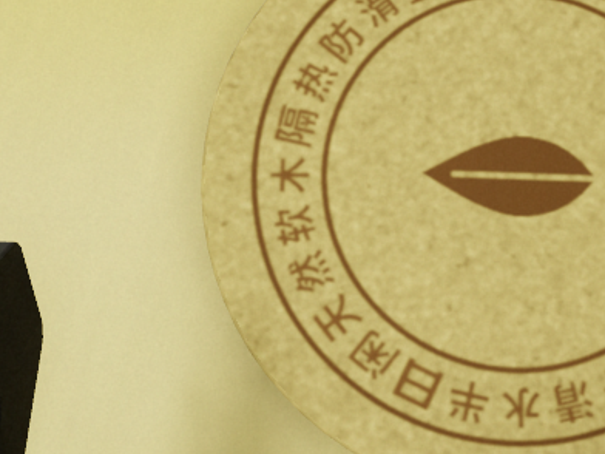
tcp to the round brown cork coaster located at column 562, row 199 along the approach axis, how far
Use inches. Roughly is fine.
2 inches ahead.
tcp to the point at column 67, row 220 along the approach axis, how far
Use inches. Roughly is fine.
2 inches ahead.
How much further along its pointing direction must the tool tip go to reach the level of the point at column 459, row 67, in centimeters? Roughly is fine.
The point at column 459, row 67 is 7 centimeters ahead.
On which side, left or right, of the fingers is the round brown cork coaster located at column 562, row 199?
Right, no doubt.
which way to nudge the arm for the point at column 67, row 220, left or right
I'd say left.
